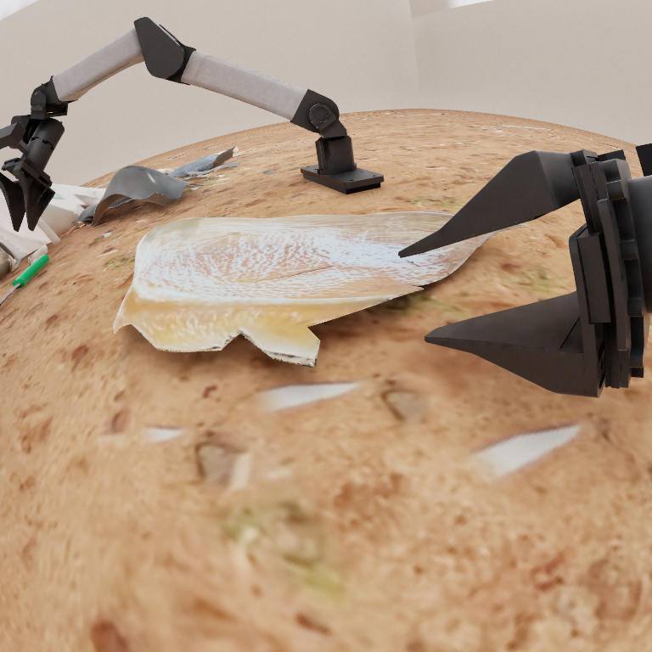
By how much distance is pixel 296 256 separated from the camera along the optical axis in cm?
30.5

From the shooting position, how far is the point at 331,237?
0.332 meters

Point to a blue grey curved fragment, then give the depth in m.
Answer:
[181,171], 0.921 m

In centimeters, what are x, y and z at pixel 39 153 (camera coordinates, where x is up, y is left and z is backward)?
(30.3, 50.3, -38.0)

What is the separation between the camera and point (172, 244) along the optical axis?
12.73 inches

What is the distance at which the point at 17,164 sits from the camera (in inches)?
13.07

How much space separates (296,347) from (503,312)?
0.107 meters

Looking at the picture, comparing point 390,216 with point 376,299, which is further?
point 390,216

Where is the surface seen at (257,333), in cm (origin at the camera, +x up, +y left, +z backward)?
(-0.4, 3.8, -18.3)

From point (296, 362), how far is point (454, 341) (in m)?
0.076

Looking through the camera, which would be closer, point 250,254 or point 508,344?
point 508,344

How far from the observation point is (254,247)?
31.9 cm

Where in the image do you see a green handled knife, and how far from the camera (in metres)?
[44, 258], 0.496 metres

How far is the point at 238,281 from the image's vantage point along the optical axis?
249 millimetres

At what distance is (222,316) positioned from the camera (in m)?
0.196

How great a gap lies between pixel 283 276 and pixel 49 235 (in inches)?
28.56

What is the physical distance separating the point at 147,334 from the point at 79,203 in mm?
892

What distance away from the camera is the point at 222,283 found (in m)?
0.241
